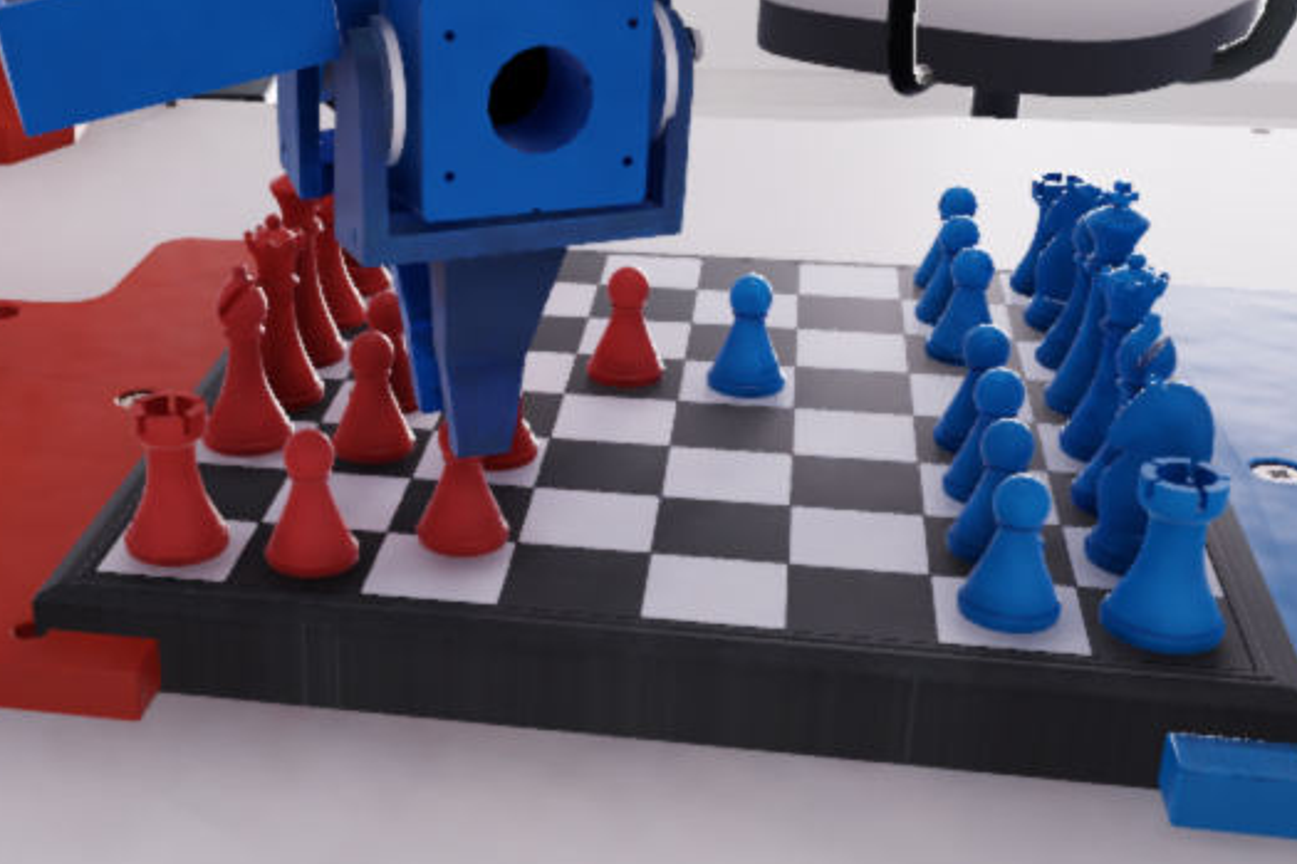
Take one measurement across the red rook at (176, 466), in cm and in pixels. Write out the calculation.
True size ≈ 2.8 cm
Opposite edges: (176, 391), (176, 566)
Size in pixels = 566 − 391 = 175 px
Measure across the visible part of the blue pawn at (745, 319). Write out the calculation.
True size ≈ 2.3 cm
Opposite edges: (745, 275), (745, 398)
Size in pixels = 398 − 275 = 123 px
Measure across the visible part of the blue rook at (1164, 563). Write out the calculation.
True size ≈ 2.8 cm
Opposite edges: (1160, 652), (1170, 458)
Size in pixels = √((1170 − 1160)² + (652 − 458)²) = 194 px
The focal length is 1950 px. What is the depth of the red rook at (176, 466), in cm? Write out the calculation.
Depth = focal length × true size / size in pixels = 1950 × 2.8 / 175 = 31.2 cm
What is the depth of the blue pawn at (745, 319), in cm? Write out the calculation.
Depth = focal length × true size / size in pixels = 1950 × 2.3 / 123 = 36.5 cm
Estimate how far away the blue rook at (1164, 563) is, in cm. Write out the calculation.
Depth = focal length × true size / size in pixels = 1950 × 2.8 / 194 = 28.1 cm
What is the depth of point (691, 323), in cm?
41.0
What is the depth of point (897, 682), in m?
0.281
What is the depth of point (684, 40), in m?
0.265
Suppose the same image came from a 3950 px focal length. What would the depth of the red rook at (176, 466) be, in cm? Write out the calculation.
Depth = focal length × true size / size in pixels = 3950 × 2.8 / 175 = 63.2 cm
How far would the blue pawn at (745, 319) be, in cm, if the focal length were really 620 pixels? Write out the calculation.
Depth = focal length × true size / size in pixels = 620 × 2.3 / 123 = 11.6 cm
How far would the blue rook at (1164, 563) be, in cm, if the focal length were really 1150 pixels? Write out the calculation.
Depth = focal length × true size / size in pixels = 1150 × 2.8 / 194 = 16.6 cm
